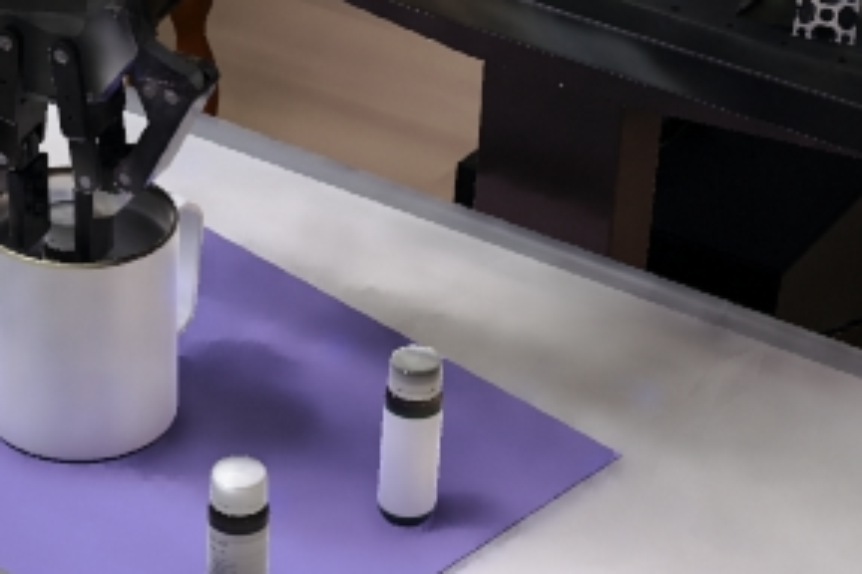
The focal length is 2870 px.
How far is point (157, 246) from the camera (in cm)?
118.6
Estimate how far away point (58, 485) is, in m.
1.212
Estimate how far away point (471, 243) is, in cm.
140.2
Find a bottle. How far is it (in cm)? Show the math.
Location: (402, 488)
Endpoints: (380, 454), (439, 458)
Apparent size = √((439 - 380)² + (458 - 454)²) = 59 px
True size ≈ 2.4 cm
Distance from the camera = focal length × true size / apparent size = 2870 × 2.4 / 59 = 116.7 cm
